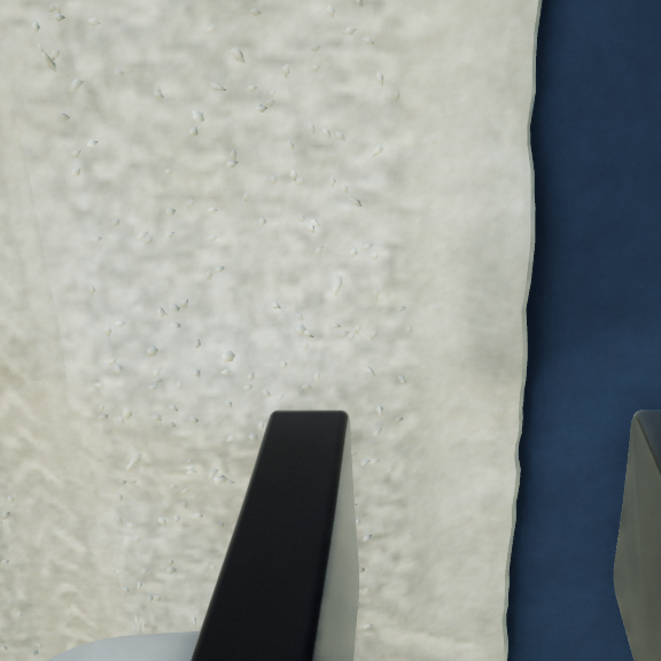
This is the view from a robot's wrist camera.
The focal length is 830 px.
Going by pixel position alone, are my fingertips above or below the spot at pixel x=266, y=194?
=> Below.
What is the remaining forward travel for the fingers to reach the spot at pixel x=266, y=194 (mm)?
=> 27 mm.
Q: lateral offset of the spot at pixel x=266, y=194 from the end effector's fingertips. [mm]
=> Left: 24 mm.
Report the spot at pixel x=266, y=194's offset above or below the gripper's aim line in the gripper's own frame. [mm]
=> Up: 23 mm.
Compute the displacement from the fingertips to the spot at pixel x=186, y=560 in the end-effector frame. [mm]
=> Left: 40 mm / down: 30 mm / forward: 27 mm.
